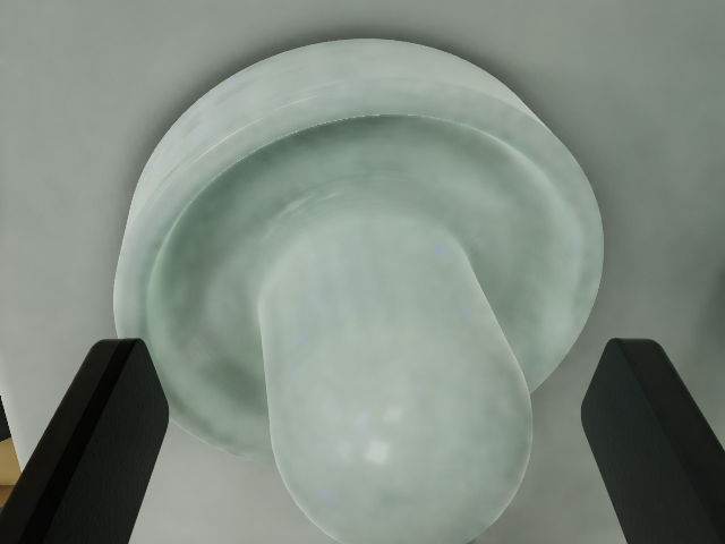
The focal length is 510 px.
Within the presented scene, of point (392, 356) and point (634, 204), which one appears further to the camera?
point (634, 204)

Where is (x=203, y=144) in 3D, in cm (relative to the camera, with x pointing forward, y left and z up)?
(7.8, 2.4, 1.9)

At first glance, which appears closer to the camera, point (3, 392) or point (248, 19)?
point (248, 19)

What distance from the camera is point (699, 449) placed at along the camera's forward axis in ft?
0.210

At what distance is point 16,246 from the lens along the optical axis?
0.107 m

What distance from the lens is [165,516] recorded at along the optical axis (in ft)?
0.562

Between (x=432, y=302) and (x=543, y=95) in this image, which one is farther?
(x=543, y=95)

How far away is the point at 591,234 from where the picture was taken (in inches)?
3.92

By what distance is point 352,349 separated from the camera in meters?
0.072

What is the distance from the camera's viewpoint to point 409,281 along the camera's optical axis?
0.082 metres

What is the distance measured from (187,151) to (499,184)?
61 millimetres

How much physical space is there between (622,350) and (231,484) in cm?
13.4

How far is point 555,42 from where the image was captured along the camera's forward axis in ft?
0.331

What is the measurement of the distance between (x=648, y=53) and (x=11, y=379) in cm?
16.3

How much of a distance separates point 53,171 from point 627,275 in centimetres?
14.1

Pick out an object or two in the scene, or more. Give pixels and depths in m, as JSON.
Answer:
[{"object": "citrus juicer", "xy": [312, 278], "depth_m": 0.087}]

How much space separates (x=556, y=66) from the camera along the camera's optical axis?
0.340ft

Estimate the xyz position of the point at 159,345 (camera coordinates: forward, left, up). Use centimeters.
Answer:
(10.3, 4.1, -1.5)
